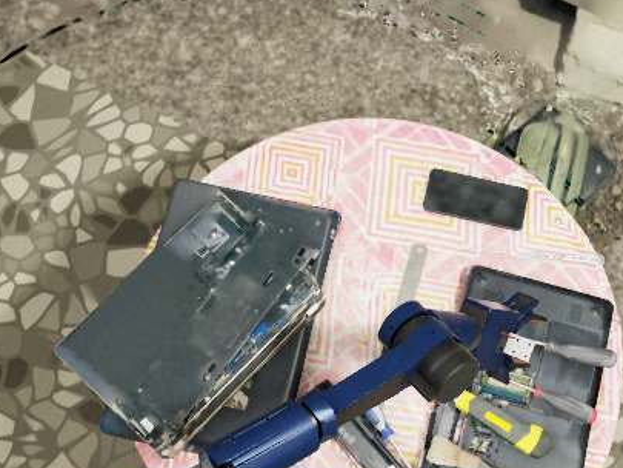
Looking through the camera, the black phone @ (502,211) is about 1.59 m away.
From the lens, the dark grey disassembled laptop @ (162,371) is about 1.46 m away.
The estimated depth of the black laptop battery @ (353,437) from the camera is 1.45 m.
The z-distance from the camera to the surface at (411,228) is 1.59 m.
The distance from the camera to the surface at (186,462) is 1.47 m.
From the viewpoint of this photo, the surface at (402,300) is 1.55 m away.
